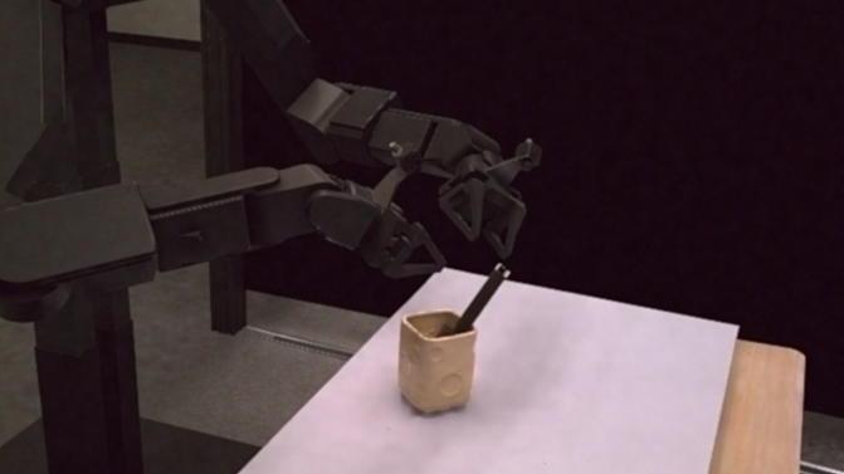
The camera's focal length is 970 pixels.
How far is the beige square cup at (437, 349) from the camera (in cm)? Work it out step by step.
True span ≈ 13.7 cm
Opposite edges: (434, 410), (439, 309)
Span in pixels = √((439 - 434)² + (410 - 309)²) = 101 px
Distance from the camera = focal length × true span / span in pixels = 970 × 13.7 / 101 = 131.6 cm
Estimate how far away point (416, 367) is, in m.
1.23
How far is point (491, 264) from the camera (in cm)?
250.7
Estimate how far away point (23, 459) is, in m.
1.80
